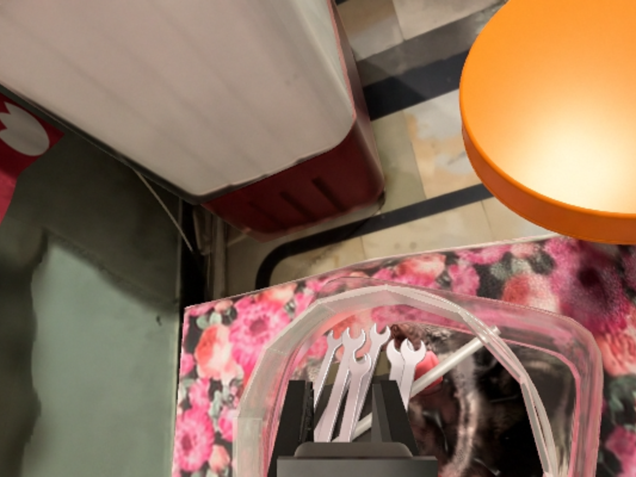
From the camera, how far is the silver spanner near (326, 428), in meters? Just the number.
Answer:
0.214
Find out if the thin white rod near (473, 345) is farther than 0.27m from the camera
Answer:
no
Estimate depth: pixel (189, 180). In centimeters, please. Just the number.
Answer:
88.9
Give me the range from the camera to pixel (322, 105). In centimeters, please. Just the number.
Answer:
76.0
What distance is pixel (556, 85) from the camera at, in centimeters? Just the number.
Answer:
15.3
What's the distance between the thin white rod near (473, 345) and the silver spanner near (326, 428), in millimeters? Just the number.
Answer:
82
